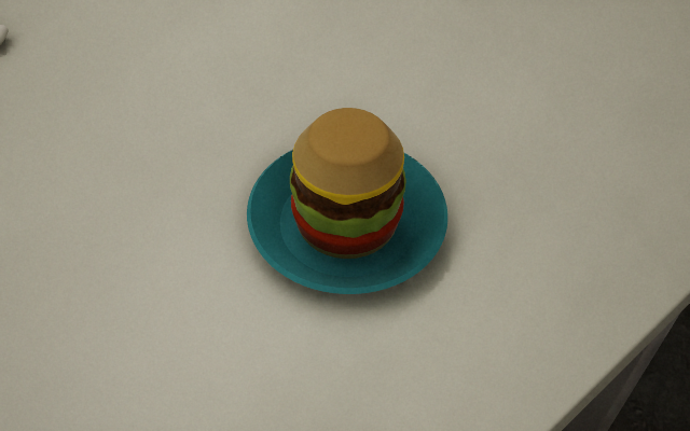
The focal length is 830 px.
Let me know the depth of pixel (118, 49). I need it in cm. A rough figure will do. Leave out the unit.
49
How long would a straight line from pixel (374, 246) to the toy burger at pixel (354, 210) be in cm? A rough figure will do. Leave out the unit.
3
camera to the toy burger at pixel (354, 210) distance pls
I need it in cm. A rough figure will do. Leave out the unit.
36
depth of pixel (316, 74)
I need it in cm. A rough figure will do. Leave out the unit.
48
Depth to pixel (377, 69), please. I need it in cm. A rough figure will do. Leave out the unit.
48
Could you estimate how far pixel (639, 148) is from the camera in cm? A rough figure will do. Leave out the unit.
44
